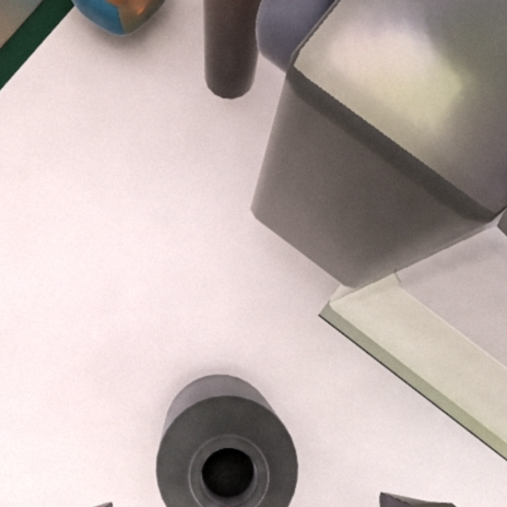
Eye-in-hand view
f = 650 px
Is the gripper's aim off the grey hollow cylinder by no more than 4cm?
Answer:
yep
